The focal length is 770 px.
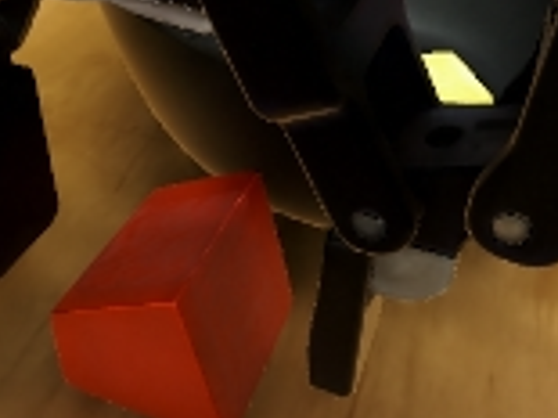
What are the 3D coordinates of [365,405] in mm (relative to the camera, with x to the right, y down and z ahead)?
(19, 41, 173)

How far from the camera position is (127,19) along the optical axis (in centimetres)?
16.3

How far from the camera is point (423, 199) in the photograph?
0.106 m

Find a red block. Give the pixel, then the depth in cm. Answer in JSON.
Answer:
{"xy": [203, 257], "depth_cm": 14.8}

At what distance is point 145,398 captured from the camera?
164 mm

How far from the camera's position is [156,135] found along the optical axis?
0.770 feet

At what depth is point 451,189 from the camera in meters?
0.103

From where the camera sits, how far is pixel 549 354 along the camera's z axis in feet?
0.602

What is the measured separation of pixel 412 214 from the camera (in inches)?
4.05

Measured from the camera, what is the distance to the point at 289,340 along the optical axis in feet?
0.603

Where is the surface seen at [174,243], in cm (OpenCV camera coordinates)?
(-2.0, 0.6, 15.7)
